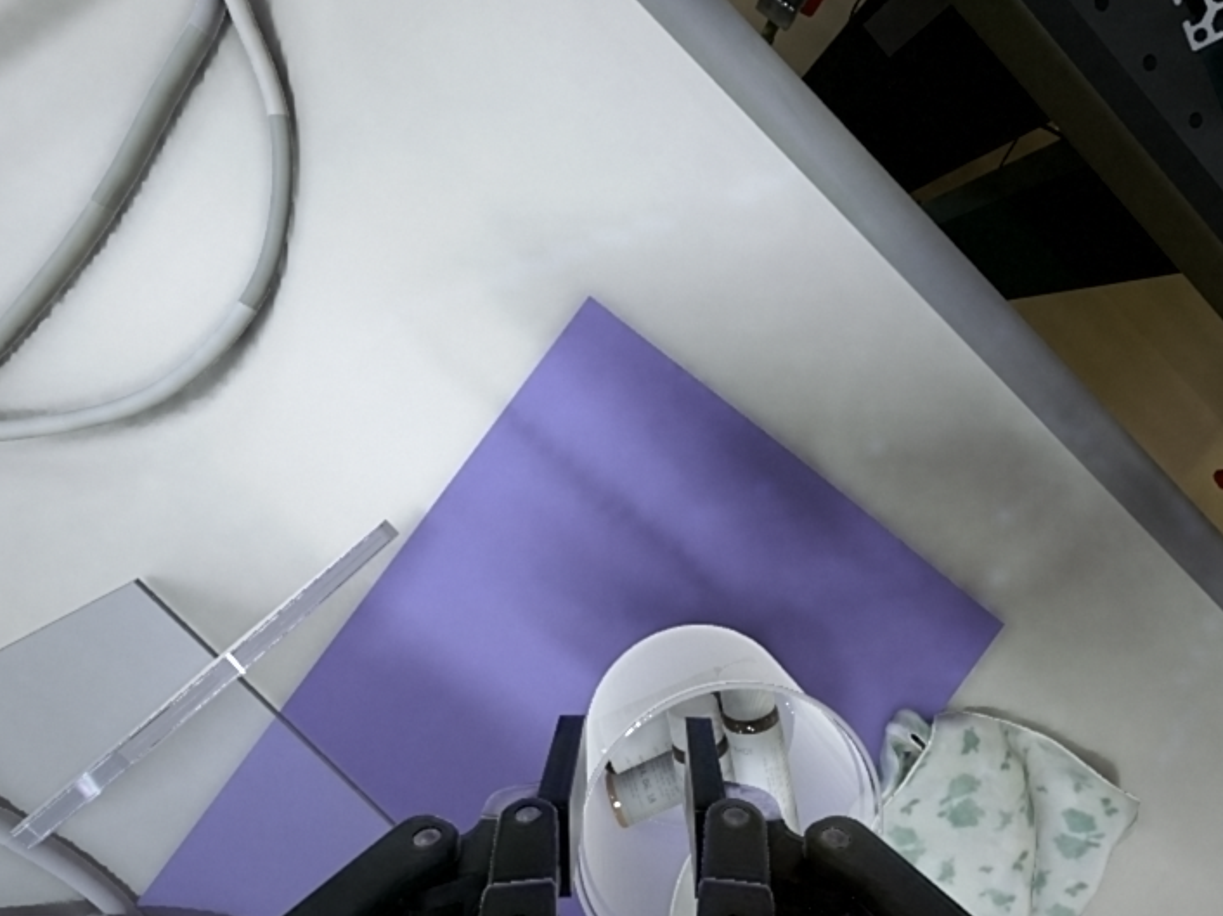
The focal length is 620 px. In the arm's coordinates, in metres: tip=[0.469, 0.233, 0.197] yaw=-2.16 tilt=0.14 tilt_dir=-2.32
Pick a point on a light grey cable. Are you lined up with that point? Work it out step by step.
Light grey cable: at (99, 206)
Going straight down, the gripper lands at: (604, 600)
Offset right in the picture ≈ -0.187 m
Offset up in the picture ≈ 0.165 m
Picture right, in the arm's axes = (cos(yaw), sin(yaw)) = (cos(-2.16), sin(-2.16)) = (-0.556, -0.831)
Picture up, in the arm's axes = (-sin(yaw), cos(yaw)) = (0.831, -0.556)
Move = offset right × picture right + offset up × picture up = -0.187 × (-0.556, -0.831) + 0.165 × (0.831, -0.556) = (0.241, 0.064) m
New position = tip + move = (0.469, 0.233) + (0.241, 0.064) = (0.710, 0.297) m
Distance to move = √(0.241² + 0.064²) = 0.249 m
Lined up (within 0.02 m)? 0.249 ≥ 0.02, so no
